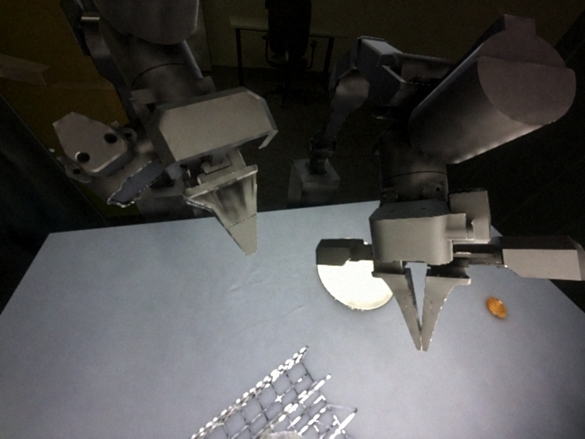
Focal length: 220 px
Q: does the point at (259, 218) exceed 90cm in distance from the camera
A: Nope.
Q: farther from camera: the silver wire rack near (292, 408) or the point at (62, 261)?
A: point at (62, 261)
Q: Distance from camera: which is greater, the point at (455, 268) or the point at (405, 386)?
A: point at (405, 386)
Q: If I'm looking through this camera, how far away is the point at (233, 400) (centimeters)? Round it.
A: 34
Q: Give the 3D distance separating the silver wire rack near (292, 408) and the point at (405, 386). (Unit: centimeters) Round it.
A: 25
Q: Would you say the point at (296, 251) sits under 30cm away from the camera?
A: Nope.
